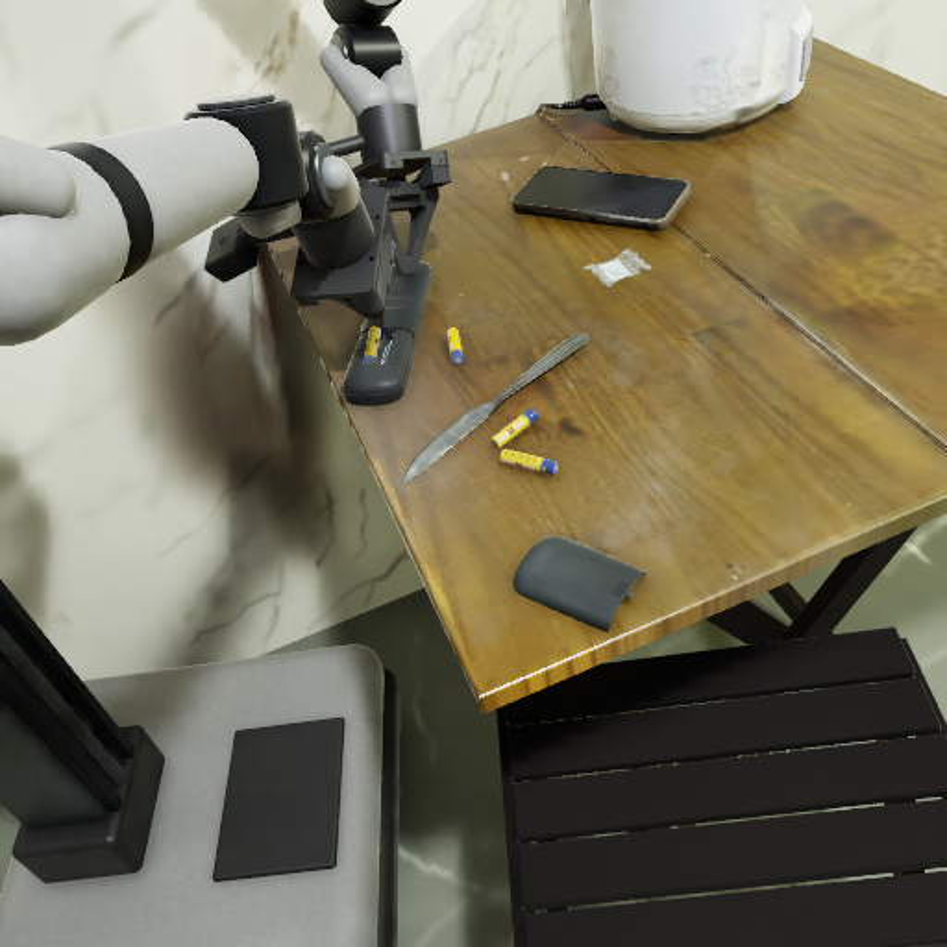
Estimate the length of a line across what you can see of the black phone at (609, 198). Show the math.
True span: about 17.2 cm
Edges: (519, 189), (682, 206)
Span in pixels = sqrt((682 - 519)^2 + (206 - 189)^2) = 164 px
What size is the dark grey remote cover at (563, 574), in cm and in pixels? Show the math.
True span: about 7.2 cm
Edges: (523, 558), (621, 599)
Span in pixels = sqrt((621 - 523)^2 + (599 - 558)^2) = 106 px
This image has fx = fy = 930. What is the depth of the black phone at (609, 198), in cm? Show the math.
Distance = focal length * true span / span in pixels = 930 * 17.2 / 164 = 97.5 cm
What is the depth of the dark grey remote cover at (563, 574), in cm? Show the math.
Distance = focal length * true span / span in pixels = 930 * 7.2 / 106 = 63.2 cm
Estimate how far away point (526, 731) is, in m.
0.88
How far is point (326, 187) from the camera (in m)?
0.60
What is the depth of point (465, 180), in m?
1.03
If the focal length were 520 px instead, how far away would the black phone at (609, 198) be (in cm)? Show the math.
Distance = focal length * true span / span in pixels = 520 * 17.2 / 164 = 54.5 cm
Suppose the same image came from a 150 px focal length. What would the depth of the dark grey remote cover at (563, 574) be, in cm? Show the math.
Distance = focal length * true span / span in pixels = 150 * 7.2 / 106 = 10.2 cm
